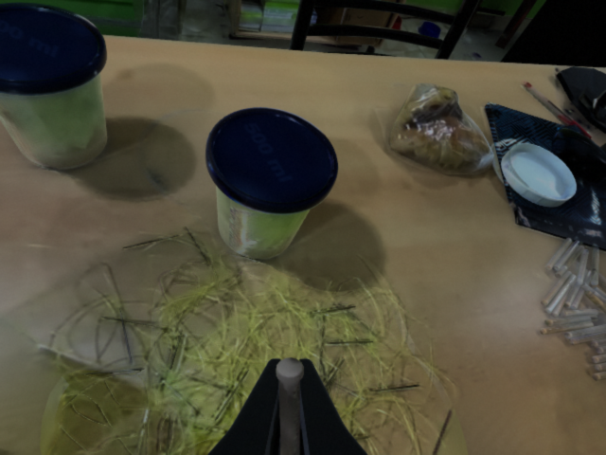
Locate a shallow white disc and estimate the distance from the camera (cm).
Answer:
(522, 167), 50.5 cm

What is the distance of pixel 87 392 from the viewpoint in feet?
0.831

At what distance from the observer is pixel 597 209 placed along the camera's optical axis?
19.80 inches

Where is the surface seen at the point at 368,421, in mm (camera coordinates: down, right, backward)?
(154, 52, -288)

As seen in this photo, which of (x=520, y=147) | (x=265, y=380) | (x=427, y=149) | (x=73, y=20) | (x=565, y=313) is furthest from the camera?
(x=520, y=147)

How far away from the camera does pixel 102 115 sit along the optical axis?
33.9 cm

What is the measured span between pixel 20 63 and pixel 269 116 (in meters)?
0.188

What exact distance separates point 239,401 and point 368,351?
0.387 ft

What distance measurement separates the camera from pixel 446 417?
0.304 metres

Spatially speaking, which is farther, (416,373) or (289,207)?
(416,373)

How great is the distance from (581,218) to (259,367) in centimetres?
46.9

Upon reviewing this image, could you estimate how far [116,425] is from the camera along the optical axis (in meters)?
0.248

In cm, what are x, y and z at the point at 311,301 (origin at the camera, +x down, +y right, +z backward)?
(6.8, 0.8, -33.1)

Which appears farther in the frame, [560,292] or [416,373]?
[560,292]

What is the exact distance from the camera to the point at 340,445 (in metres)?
0.064

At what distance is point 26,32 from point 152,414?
1.018 feet

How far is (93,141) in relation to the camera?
34.0 cm

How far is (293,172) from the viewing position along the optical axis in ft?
0.920
